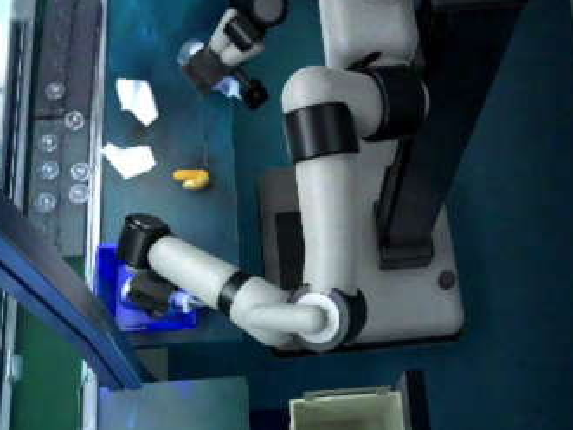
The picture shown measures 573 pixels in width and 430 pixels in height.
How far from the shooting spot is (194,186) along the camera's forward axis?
1.454 meters

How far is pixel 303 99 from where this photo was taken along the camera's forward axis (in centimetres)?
95.5

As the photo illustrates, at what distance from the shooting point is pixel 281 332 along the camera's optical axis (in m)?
1.001

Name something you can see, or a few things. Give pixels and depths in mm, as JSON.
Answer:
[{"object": "dark jig plate", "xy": [64, 215], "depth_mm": 1442}, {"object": "white tissue", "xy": [130, 91], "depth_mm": 1545}, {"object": "white wipe", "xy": [125, 162], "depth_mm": 1492}]

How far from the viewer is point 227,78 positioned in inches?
59.17

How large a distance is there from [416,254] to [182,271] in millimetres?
945

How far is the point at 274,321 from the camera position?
0.973 metres

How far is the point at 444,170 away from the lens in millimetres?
1505

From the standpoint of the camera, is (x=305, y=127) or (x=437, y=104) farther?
(x=437, y=104)

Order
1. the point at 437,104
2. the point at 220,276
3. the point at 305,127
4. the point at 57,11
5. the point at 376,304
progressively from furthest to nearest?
the point at 376,304, the point at 57,11, the point at 437,104, the point at 220,276, the point at 305,127

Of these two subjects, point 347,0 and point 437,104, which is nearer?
point 347,0

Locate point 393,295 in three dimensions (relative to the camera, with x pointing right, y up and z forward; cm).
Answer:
(26.0, -19.5, 194.2)

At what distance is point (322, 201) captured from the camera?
3.138ft

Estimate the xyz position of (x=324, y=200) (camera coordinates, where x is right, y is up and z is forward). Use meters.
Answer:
(0.045, 0.017, 0.956)

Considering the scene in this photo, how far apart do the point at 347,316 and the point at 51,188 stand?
28.46 inches

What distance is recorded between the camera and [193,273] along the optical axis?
1048 mm

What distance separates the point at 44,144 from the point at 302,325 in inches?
29.39

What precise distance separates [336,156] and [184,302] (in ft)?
1.525
